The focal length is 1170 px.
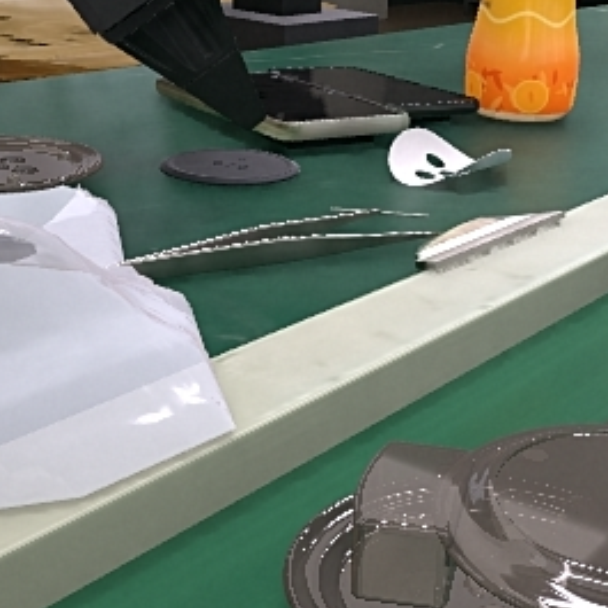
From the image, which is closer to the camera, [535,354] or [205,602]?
[205,602]

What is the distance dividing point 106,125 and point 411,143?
0.171 m

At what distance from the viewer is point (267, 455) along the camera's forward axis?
303 millimetres

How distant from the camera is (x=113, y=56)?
5.887ft

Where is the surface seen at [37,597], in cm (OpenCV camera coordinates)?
(-5.7, 6.3, 25.1)

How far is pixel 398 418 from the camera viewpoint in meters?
0.344

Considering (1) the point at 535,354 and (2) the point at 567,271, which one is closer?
(1) the point at 535,354

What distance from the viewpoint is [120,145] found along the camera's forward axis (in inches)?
23.74

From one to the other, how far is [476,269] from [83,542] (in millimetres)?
207

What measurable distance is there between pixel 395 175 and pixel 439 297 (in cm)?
17.3

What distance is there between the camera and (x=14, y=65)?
174.0 centimetres

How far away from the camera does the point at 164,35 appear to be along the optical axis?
0.480 metres

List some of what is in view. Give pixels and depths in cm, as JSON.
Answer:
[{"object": "grey-brown metallic component", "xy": [560, 517], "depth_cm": 23.5}, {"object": "black phone", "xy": [297, 111], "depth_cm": 62.9}]

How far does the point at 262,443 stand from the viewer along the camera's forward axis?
0.301 meters

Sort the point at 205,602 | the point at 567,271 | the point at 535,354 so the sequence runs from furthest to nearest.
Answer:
the point at 567,271 > the point at 535,354 > the point at 205,602

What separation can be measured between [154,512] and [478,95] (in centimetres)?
47.6

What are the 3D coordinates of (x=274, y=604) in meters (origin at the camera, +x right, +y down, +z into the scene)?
(-0.007, 0.066, 0.254)

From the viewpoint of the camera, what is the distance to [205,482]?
0.938 feet
